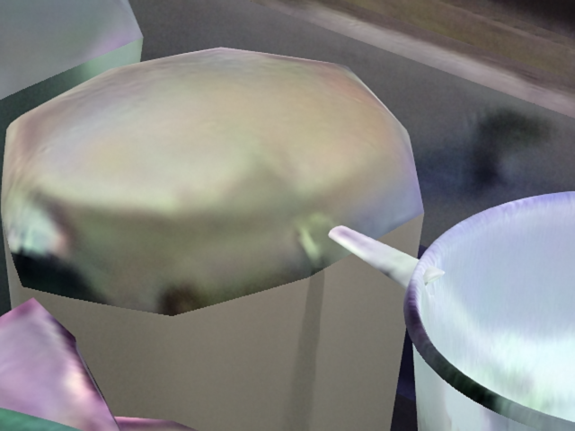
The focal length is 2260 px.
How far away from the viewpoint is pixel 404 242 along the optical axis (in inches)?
24.51

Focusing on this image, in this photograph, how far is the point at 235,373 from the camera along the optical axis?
1.967 ft

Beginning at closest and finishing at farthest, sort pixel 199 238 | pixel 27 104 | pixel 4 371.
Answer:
pixel 4 371 < pixel 199 238 < pixel 27 104

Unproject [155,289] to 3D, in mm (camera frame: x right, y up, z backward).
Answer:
(-34, -19, -586)

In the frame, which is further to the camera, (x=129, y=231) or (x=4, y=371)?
(x=129, y=231)

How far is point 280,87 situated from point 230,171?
0.155 feet

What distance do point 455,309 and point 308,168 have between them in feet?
0.183

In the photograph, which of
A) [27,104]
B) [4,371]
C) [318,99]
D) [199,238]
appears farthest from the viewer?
[27,104]

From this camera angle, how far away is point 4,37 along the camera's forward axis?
2.406 feet

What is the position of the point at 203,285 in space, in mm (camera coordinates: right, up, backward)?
(-22, -18, -586)

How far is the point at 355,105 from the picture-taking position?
25.04 inches

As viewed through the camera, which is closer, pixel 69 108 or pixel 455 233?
pixel 455 233

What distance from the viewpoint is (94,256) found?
59.1cm

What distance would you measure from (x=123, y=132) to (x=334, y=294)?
0.072 m

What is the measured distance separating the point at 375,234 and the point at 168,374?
0.224 feet

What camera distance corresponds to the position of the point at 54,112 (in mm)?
623

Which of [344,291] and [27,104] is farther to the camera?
[27,104]

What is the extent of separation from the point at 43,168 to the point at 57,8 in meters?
0.154

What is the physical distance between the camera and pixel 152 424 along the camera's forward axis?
0.541m

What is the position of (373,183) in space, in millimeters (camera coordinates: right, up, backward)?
(23, 9, -613)

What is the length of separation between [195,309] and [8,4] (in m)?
0.192

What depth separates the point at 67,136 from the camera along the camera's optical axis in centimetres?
61.1

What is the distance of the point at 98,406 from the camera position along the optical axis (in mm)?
541
